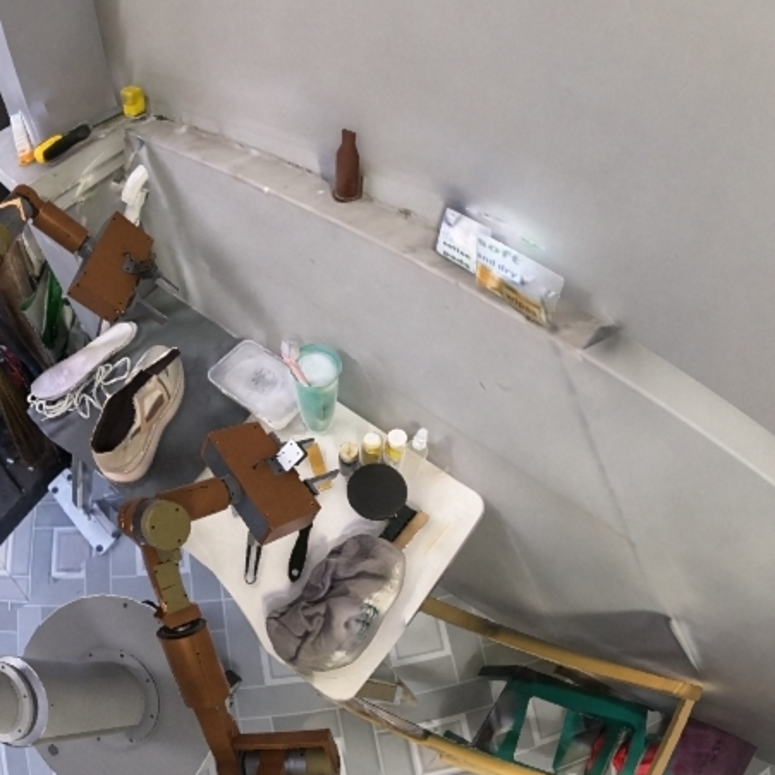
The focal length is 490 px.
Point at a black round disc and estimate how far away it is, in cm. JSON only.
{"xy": [365, 492], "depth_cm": 75.6}
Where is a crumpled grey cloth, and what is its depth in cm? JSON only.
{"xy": [341, 593], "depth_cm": 62.6}
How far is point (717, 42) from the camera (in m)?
0.229
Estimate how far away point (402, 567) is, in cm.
68.7
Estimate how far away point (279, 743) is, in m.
0.442
